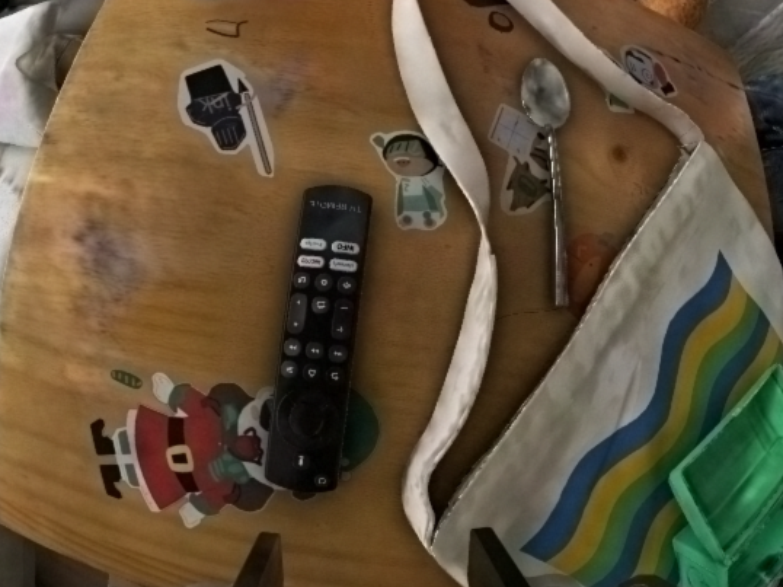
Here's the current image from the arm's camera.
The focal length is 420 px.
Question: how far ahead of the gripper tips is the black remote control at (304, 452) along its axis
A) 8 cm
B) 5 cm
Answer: A

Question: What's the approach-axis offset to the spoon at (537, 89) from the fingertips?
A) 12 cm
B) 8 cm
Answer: A

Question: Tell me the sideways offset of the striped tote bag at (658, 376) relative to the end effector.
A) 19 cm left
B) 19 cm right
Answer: B

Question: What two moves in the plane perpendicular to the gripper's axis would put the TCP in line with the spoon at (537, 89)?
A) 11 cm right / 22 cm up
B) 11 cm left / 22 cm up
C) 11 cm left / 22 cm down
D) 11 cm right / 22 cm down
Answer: A

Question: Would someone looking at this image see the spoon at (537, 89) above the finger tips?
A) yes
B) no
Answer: A

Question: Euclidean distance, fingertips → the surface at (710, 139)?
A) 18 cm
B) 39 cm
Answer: B

